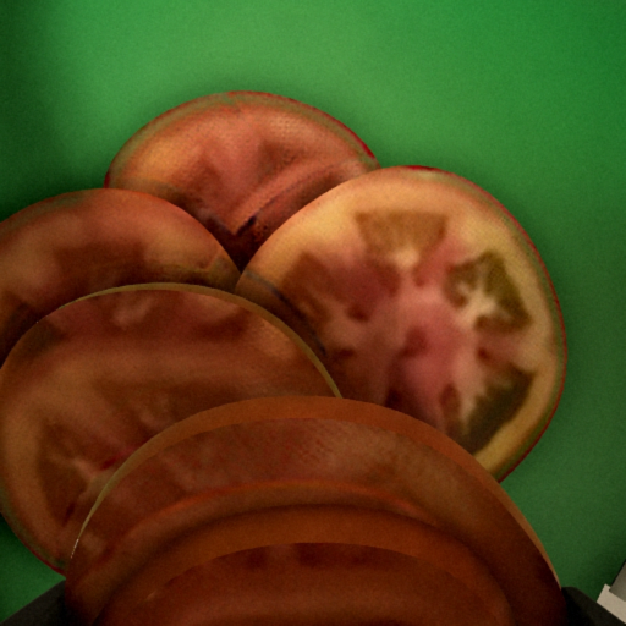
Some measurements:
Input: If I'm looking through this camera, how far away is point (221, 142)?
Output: 13.6 centimeters, roughly.
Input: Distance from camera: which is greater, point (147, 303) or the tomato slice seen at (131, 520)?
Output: Point (147, 303) is the farther one.
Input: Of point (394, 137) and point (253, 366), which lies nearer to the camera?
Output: Point (253, 366) is closer to the camera.
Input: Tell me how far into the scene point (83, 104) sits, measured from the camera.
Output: 14.1 centimeters.
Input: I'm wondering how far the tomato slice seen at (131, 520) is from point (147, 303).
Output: It comes to 3.9 centimeters.
